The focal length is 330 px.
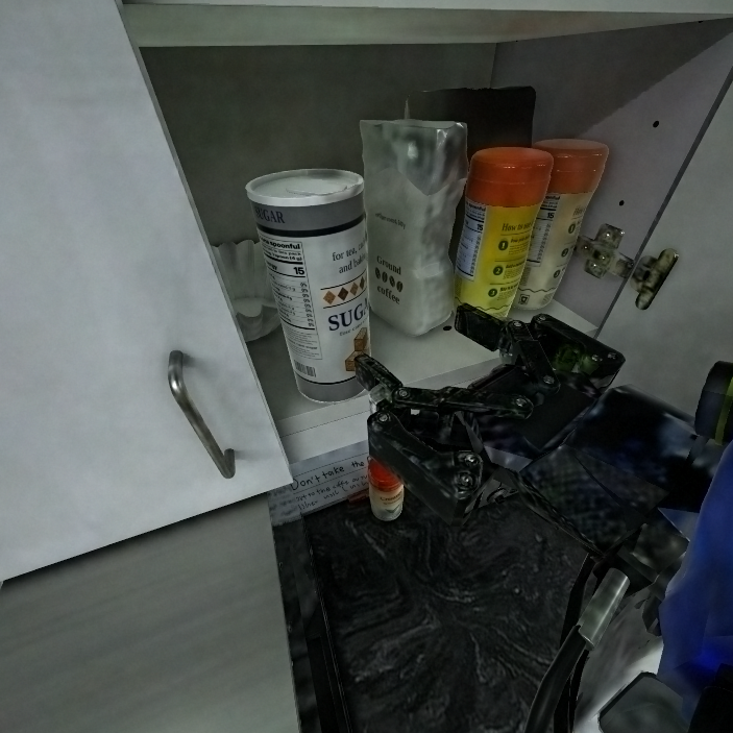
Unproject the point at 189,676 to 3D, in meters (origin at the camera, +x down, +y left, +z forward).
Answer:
(0.219, 0.124, 0.233)

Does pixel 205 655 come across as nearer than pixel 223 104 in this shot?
Yes

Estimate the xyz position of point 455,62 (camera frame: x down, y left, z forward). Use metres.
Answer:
(-0.386, -0.115, 0.434)

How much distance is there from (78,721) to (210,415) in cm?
21.4

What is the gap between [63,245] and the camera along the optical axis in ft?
0.525

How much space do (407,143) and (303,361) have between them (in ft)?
0.657

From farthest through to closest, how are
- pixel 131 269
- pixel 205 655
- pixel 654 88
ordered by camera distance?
1. pixel 654 88
2. pixel 205 655
3. pixel 131 269

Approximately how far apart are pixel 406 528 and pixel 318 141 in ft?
2.397

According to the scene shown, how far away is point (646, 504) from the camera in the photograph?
11.2cm

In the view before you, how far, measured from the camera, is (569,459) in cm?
12.8

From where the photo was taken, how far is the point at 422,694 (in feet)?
1.736

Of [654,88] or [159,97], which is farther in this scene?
[159,97]

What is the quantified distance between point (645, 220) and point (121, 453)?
492mm

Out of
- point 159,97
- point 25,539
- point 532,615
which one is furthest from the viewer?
point 532,615

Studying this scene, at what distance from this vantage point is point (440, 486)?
5.26 inches

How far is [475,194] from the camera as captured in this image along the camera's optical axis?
314 mm

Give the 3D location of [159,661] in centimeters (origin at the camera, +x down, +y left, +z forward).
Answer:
(21.4, 14.9, 24.1)

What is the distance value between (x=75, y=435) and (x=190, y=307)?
0.393 feet

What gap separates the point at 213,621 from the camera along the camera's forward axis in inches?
10.10

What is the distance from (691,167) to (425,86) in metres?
0.321

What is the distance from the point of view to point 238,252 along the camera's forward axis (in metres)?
0.466

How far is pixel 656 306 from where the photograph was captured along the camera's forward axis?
0.312 meters

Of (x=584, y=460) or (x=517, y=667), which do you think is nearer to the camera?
(x=584, y=460)
